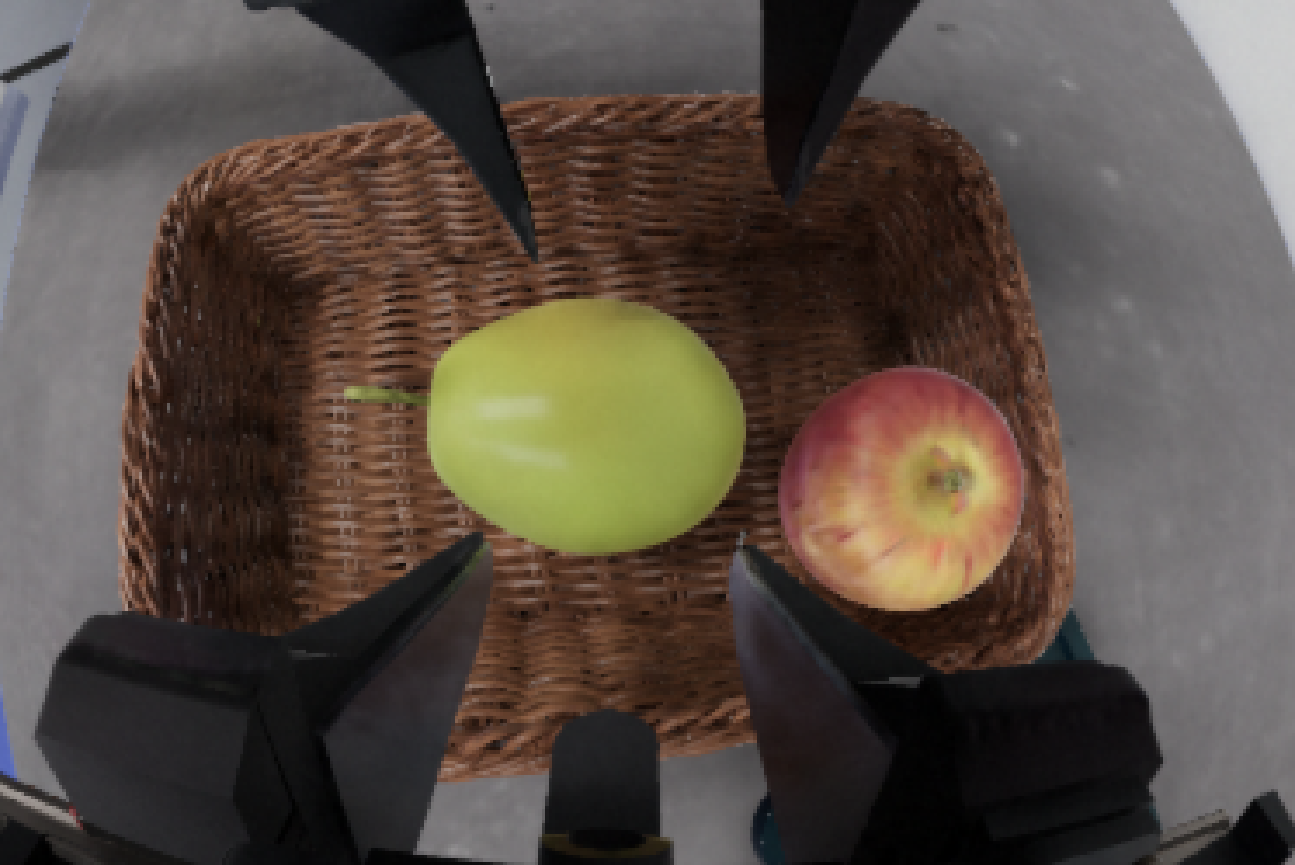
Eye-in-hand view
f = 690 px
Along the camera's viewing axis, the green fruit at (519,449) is 15.6 centimeters out.
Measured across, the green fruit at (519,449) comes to 7.6 centimeters.
